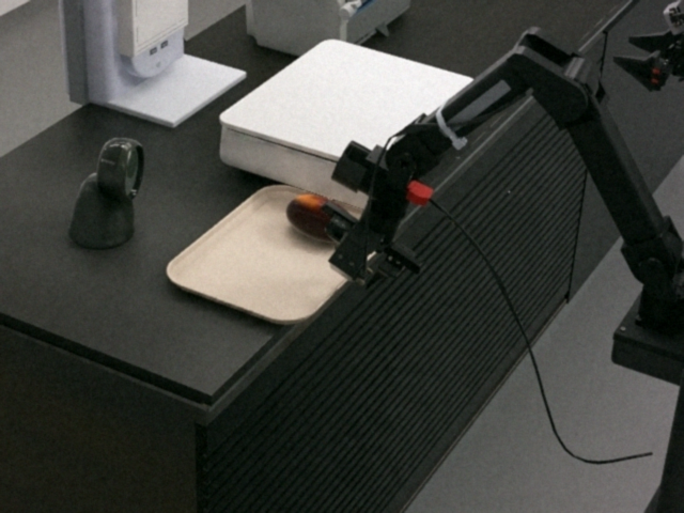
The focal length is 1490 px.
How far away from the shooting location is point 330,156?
235.5 centimetres

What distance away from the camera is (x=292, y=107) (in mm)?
2481

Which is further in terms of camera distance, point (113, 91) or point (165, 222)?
point (113, 91)

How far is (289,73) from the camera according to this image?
2588 millimetres

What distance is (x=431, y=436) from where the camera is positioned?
2901 mm

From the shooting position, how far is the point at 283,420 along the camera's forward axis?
2.241m

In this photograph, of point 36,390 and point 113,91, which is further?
point 113,91

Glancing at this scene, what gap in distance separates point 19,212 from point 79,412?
0.396 metres

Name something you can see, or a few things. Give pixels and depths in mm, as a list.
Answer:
- barcode scanner [97,218]: 2278 mm
- terminal [123,61]: 2647 mm

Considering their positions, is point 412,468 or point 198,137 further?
point 412,468

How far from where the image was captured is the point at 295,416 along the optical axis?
227.4 centimetres

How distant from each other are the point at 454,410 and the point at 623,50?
915 mm

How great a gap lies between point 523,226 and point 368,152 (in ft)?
3.283

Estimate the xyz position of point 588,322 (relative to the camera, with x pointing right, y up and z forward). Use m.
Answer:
(0.620, -0.165, 3.753)

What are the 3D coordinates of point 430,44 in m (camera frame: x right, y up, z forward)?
(0.174, 0.420, 2.951)

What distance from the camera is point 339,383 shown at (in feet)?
7.874

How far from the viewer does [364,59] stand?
264.6 centimetres

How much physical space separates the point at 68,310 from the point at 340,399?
49.9cm
